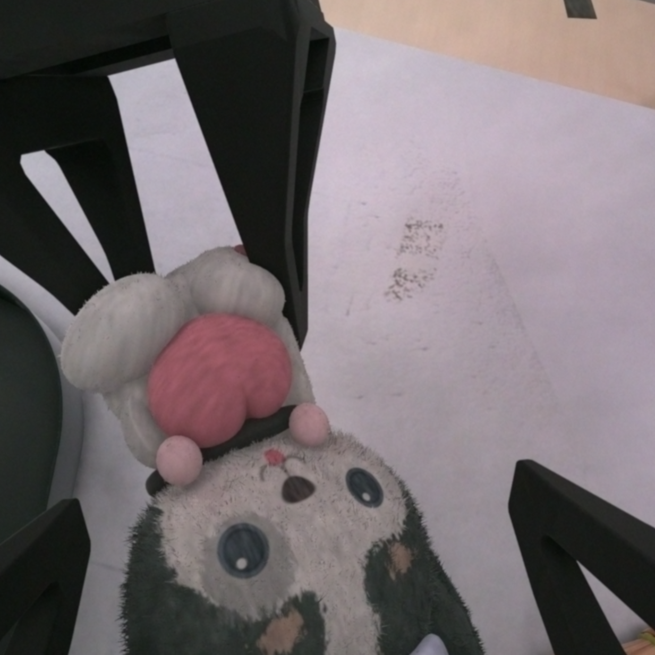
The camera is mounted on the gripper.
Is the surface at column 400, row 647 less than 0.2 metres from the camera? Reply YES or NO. YES
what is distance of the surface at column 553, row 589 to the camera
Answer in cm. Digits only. 9.8
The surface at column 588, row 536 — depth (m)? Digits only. 0.086
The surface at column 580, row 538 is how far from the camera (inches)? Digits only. 3.5
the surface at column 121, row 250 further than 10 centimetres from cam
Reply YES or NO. YES
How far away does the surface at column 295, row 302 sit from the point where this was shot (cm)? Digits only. 12.8
